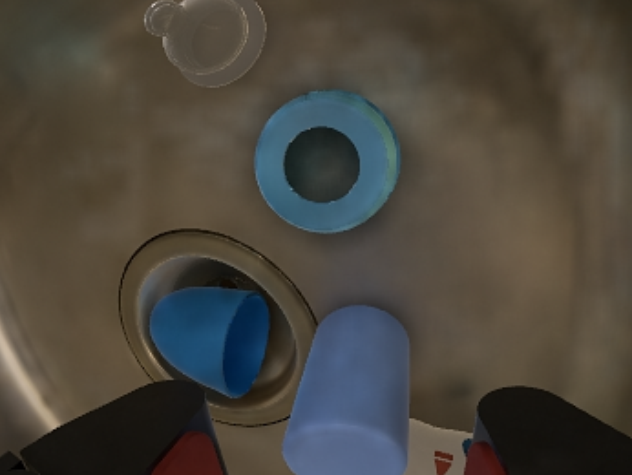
Taking depth into account, the blue bottle collar ring at (x=380, y=174) and the point at (x=214, y=141) are 6.9 cm apart.
Depth comparison of the blue bottle collar ring at (x=380, y=174) and the point at (x=108, y=242): the farther is the point at (x=108, y=242).
Relative to the camera, the point at (x=271, y=318) sits at a depth of 18.3 cm.
The point at (x=214, y=141) has a depth from the camera of 12.4 cm.
